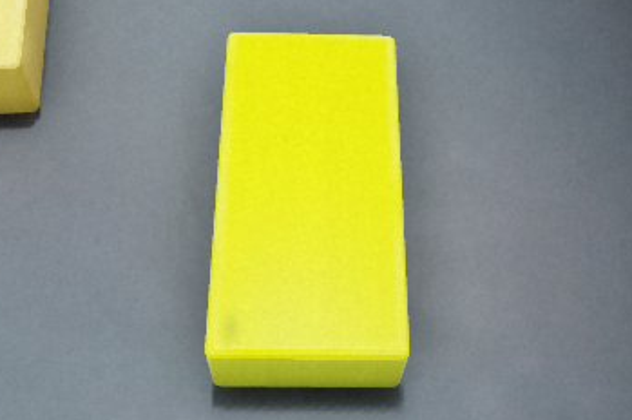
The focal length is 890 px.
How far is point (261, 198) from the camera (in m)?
0.144
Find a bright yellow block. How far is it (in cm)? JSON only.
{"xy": [308, 274], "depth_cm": 13.7}
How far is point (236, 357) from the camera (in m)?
0.131
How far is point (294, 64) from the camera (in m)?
0.157
